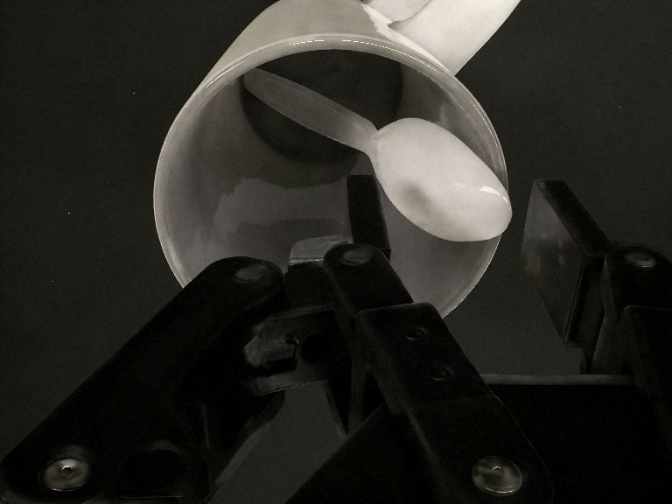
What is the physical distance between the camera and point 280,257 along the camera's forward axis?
234 mm

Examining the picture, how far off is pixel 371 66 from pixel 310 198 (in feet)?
0.188

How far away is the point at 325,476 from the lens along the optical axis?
89mm

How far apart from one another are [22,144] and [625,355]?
0.861 ft

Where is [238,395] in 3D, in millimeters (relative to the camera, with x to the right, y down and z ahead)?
(-17, 25, 129)

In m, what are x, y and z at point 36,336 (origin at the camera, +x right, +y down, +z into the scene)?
(-0.137, 0.039, 0.343)

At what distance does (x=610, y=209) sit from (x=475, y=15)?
0.171 meters

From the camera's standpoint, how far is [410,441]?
90 mm

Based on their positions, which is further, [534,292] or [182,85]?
[534,292]

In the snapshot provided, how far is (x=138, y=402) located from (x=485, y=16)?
0.430 feet

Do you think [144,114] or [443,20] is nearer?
[443,20]

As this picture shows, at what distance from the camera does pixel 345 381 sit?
5.29 inches

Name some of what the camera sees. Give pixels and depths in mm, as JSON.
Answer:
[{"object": "white utensil", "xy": [457, 178], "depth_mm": 179}]

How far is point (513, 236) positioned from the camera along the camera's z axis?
1.079 ft

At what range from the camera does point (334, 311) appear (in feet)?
0.409

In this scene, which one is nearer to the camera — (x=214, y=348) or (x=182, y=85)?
(x=214, y=348)

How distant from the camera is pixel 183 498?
0.273ft

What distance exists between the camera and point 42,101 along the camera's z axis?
0.966ft
